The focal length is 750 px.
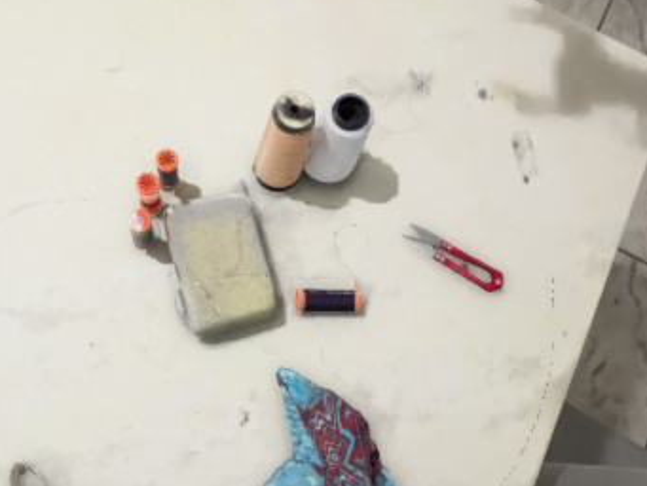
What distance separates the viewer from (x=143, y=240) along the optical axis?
63.9 centimetres

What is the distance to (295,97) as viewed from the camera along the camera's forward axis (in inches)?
23.33

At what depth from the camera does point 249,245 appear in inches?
25.56

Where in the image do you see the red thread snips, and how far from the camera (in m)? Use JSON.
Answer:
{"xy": [458, 253], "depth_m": 0.712}

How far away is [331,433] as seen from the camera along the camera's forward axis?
0.635 m

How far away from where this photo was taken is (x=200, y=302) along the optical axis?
629mm

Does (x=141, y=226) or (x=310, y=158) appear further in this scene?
(x=310, y=158)

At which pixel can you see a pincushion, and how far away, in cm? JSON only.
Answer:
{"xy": [232, 234], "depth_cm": 64.8}

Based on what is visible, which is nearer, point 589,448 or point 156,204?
point 156,204

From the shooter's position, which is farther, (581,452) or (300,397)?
(581,452)

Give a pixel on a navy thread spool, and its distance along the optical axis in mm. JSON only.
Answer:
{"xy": [327, 302], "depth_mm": 666}

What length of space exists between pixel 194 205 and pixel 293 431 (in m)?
0.212

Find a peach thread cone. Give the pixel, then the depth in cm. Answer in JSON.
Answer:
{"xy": [277, 145], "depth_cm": 61.6}

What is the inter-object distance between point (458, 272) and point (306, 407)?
0.631ft

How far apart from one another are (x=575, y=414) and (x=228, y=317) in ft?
2.608

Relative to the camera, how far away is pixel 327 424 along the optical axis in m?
0.637

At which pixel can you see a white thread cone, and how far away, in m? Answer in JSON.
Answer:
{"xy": [346, 139], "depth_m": 0.618}

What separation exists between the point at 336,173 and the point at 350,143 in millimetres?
64

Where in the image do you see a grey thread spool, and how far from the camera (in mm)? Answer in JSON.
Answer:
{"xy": [145, 230], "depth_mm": 615}

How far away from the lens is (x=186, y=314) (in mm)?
639

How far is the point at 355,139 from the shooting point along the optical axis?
2.032ft

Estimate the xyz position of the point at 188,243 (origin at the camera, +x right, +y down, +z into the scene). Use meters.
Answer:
(-0.116, 0.001, 0.640)

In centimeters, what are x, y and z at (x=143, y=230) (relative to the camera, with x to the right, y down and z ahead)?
(-14.9, -1.0, 61.4)
